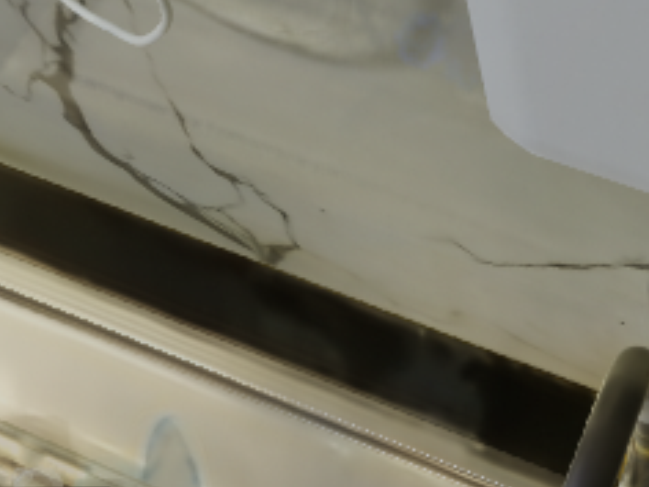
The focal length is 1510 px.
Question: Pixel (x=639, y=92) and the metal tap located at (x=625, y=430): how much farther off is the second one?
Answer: About 37.5 centimetres.

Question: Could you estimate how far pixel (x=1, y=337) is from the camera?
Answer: About 123.2 centimetres.

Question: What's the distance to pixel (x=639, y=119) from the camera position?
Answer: About 46.2 centimetres.

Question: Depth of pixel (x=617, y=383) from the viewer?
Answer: About 83.8 centimetres.

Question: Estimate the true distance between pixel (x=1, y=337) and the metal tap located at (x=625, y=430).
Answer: About 58.4 centimetres.

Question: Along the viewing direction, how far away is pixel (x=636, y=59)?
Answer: About 43.6 centimetres.

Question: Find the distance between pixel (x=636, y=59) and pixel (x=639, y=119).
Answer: About 3.1 centimetres.

